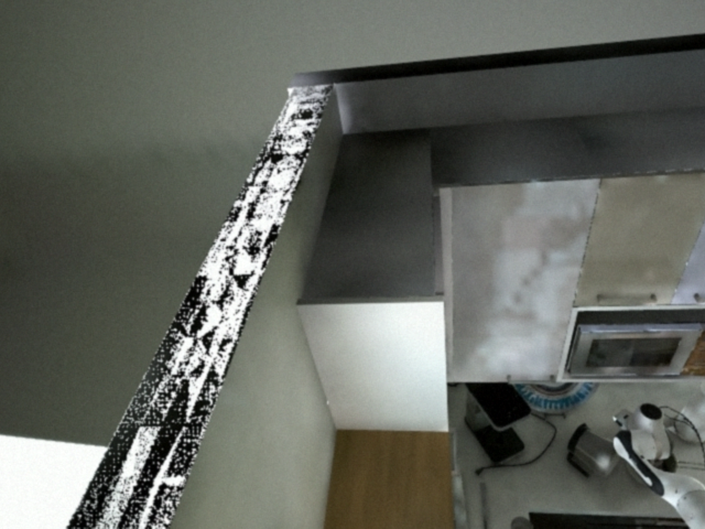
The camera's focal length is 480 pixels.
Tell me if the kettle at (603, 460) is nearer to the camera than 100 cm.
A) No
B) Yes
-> A)
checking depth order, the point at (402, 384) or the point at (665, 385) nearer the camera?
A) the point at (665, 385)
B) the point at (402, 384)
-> B)
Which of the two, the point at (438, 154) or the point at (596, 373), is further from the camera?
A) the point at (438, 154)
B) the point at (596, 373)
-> B)
